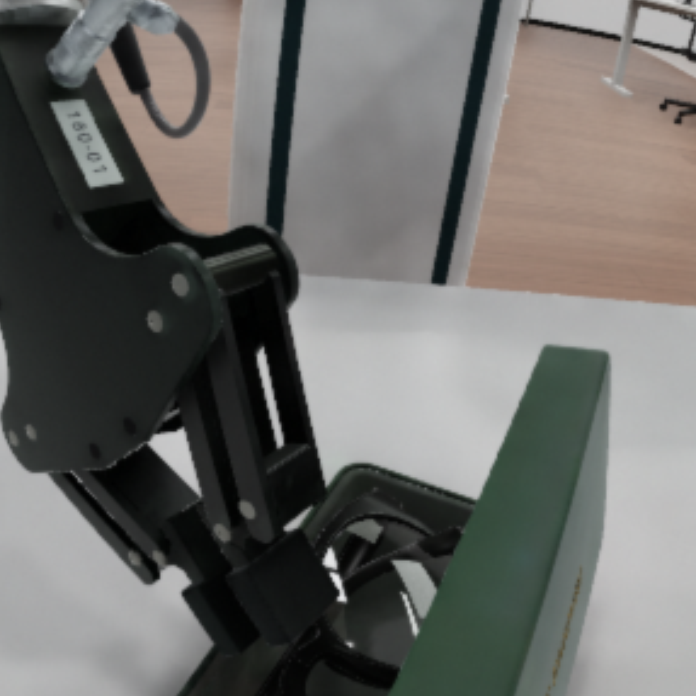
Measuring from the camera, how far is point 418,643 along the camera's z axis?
3.95 inches

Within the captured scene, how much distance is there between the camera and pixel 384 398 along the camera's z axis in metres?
0.282

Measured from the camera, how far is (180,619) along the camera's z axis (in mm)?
189

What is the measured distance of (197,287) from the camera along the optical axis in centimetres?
11.8

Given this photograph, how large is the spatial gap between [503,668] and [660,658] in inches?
4.84

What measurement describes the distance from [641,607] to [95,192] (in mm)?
188

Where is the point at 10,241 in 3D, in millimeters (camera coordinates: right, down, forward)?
(-73, -22, 146)

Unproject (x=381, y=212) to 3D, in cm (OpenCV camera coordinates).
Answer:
(2.8, -11.3, 60.5)

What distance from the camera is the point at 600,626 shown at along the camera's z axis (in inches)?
7.72

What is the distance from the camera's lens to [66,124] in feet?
0.460

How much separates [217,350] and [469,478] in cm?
14.5

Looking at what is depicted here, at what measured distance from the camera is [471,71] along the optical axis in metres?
0.546

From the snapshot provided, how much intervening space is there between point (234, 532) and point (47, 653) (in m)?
0.079

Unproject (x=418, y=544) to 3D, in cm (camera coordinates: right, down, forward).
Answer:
(1.9, 5.5, 20.2)

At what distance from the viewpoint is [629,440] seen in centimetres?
27.2

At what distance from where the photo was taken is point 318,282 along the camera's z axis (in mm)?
356
